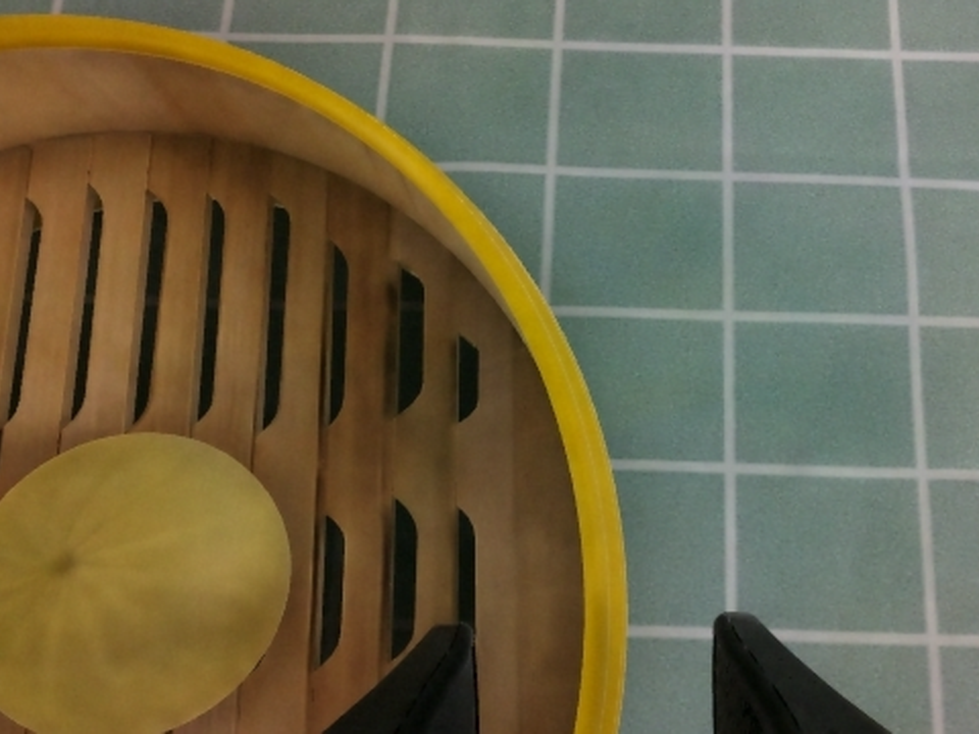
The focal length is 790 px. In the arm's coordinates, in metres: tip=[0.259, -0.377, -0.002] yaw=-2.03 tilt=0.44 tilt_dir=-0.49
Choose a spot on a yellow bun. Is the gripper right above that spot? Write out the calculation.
Yellow bun: pixel (52, 637)
Where the gripper would land: (585, 668)
Error right in the image ≈ -0.084 m
Error up in the image ≈ 0.007 m
Image right, in the arm's axes = (cos(yaw), sin(yaw)) = (cos(-2.03), sin(-2.03)) = (-0.443, -0.896)
Image up, in the arm's axes = (-sin(yaw), cos(yaw)) = (0.896, -0.443)
Move = error right * image right + error up * image up = -0.084 * (-0.443, -0.896) + 0.007 * (0.896, -0.443) = (0.043, 0.072) m
New position = tip + move = (0.259, -0.377) + (0.043, 0.072) = (0.302, -0.305) m
Length of the move = sqrt(0.043^2 + 0.072^2) = 0.084 m
Lined up (within 0.02 m)? 0.084 >= 0.02, so no
